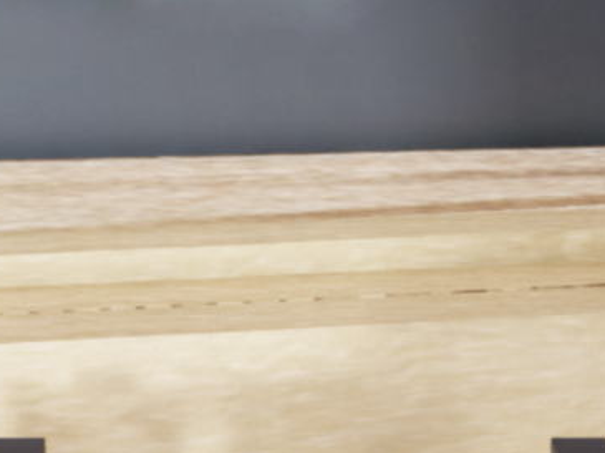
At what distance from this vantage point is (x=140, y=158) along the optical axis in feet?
1.046

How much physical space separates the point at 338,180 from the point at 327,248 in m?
0.063

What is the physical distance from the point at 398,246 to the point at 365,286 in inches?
0.46

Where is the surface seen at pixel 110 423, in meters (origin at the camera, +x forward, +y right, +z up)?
(0.218, -0.028, -0.028)

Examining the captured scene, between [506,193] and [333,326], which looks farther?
[506,193]

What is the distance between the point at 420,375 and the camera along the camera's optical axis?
0.742 ft

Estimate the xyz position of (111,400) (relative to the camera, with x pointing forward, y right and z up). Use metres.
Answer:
(0.217, -0.027, -0.025)

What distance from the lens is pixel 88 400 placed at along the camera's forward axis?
0.709 feet

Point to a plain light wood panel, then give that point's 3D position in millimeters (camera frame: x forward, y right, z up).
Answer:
[496, 281], at (242, 32, -9)

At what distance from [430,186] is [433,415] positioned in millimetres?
84

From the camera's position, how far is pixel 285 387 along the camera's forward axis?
0.222m

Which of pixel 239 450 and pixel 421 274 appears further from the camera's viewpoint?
pixel 421 274

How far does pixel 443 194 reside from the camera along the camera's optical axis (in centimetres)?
29.7

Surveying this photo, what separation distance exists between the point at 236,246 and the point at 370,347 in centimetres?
3.1

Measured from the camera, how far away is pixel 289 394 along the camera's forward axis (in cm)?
22.2

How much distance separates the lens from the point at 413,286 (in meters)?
0.239

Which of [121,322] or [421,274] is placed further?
[421,274]

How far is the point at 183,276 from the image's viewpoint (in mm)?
240
